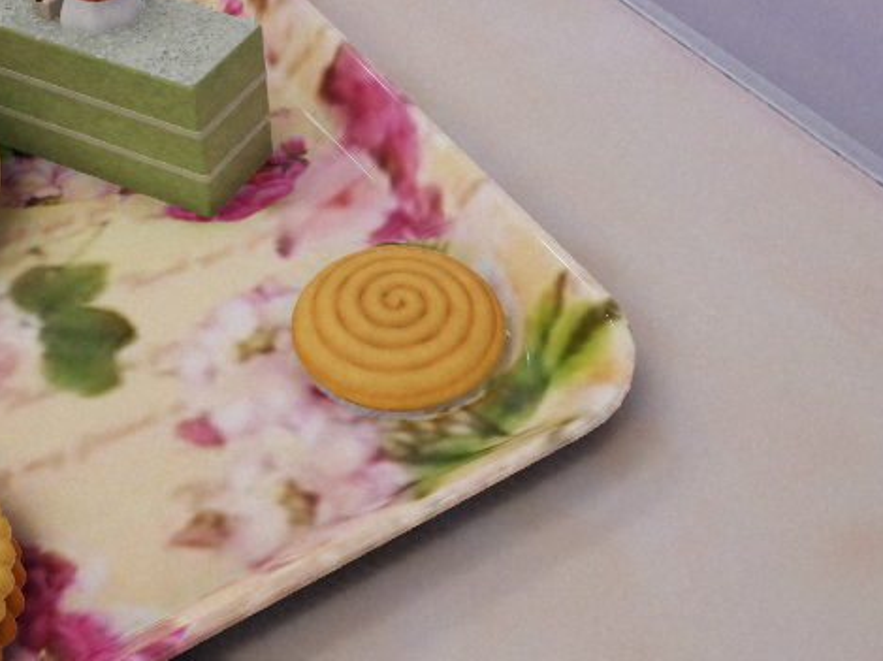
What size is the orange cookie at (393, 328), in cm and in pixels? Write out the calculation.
Real size ≈ 4.2 cm
Endpoints: (292, 328), (506, 328)
Apparent size = 506 - 292 = 214 px
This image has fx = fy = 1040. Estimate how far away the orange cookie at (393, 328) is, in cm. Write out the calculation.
Distance from the camera = focal length · real size / apparent size = 1040 · 4.2 / 214 = 20.4 cm
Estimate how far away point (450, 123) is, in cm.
26.1
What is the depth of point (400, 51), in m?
0.282
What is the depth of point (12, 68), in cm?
22.1
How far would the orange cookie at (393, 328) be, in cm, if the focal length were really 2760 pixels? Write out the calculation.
Distance from the camera = focal length · real size / apparent size = 2760 · 4.2 / 214 = 54.2 cm
